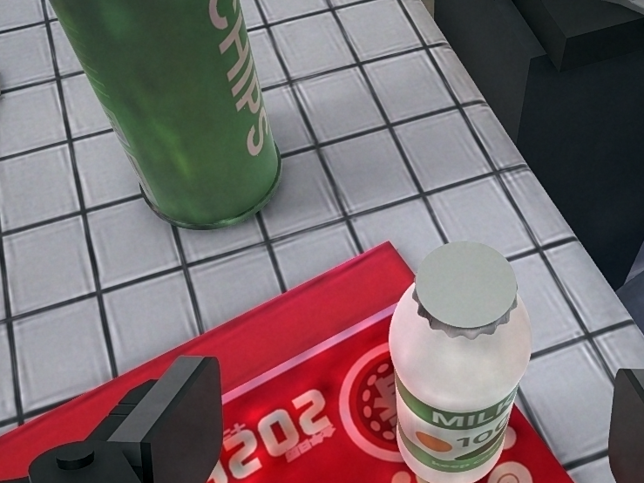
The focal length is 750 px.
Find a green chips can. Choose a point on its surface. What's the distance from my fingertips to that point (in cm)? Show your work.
Where the fingertips would meet: at (416, 399), depth ≈ 15.4 cm
Green chips can: at (144, 77), depth ≈ 26.5 cm
Ahead = object depth - fingertip depth = 26.5 - 15.4 = 11.1 cm
Right of the fingertips ≈ -9.6 cm
Down from the fingertips ≈ -9.6 cm
Straight-line distance = sqrt(ahead^2 + right^2 + down^2) = sqrt(11.1^2 + (-9.6)^2 + (-9.6)^2) = 17.5 cm
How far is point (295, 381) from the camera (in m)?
0.293
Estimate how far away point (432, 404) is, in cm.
19.9
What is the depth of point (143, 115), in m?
0.282
